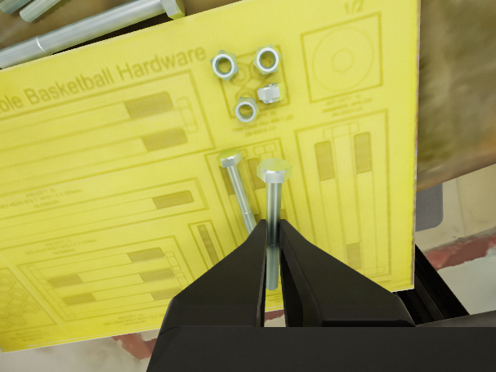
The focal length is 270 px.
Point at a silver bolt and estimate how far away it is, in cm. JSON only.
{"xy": [234, 156], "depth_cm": 15.5}
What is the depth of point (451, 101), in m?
0.16
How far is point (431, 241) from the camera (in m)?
1.12
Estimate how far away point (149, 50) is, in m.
0.14
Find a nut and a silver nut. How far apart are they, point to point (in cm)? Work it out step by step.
Nut: at (249, 119), depth: about 14.9 cm
Silver nut: at (274, 92), depth: about 13.8 cm
Offset across the image: about 1.7 cm
Depth offset = 14.9 - 13.8 = 1.1 cm
Straight-line distance = sqrt(offset across the image^2 + depth offset^2) = sqrt(1.7^2 + 1.1^2) = 2.0 cm
